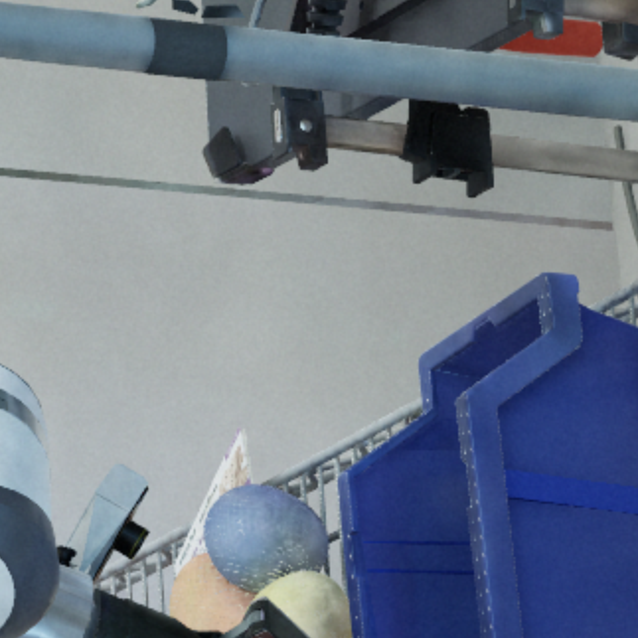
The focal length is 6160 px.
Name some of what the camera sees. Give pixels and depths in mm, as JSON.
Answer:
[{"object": "blue plastic bin", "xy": [528, 399], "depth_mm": 3179}]

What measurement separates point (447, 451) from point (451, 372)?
0.05 meters

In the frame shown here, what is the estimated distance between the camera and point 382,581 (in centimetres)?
324.3

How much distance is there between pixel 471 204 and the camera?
4580 millimetres

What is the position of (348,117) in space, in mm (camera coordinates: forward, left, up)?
(3480, -17, 114)

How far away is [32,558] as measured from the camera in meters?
3.09

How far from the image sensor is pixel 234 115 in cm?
359.9

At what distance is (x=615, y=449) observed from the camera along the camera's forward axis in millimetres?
3203

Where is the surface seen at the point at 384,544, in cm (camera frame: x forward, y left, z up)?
(325.1, -3.4, -11.9)

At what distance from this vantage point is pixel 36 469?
3.14 metres

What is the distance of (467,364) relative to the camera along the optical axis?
3.30 meters

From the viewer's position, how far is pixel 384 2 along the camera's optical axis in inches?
135.05
